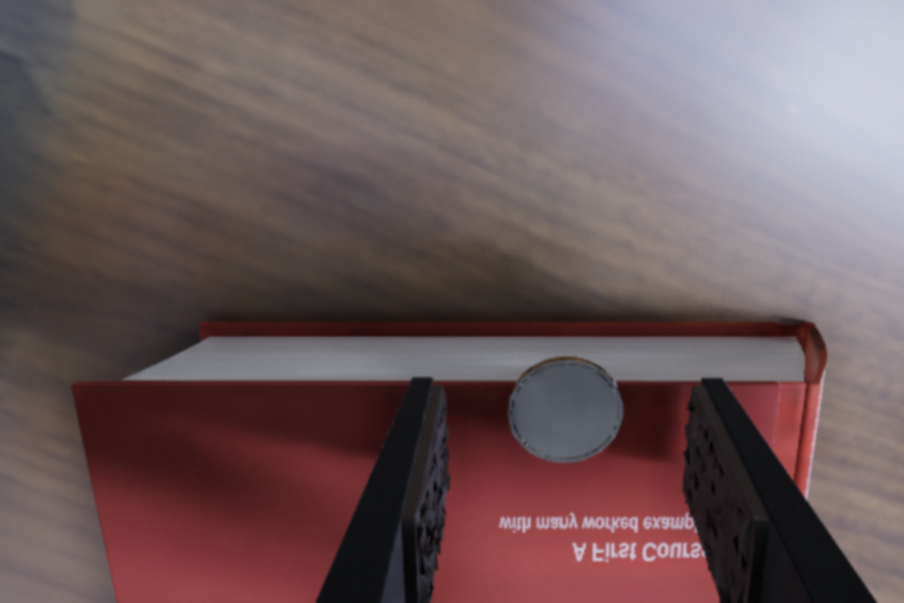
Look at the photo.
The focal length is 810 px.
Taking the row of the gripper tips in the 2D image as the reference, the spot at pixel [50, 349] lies above it.
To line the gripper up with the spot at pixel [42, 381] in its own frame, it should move 0.13 metres left and 0.01 metres down.
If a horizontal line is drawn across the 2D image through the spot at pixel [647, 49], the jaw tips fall below it.
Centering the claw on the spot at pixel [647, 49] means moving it 0.02 metres right and 0.07 metres up.
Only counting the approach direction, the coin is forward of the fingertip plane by 0.01 metres.
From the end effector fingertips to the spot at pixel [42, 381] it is 0.14 metres.
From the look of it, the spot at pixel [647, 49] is 0.18 metres from the camera.
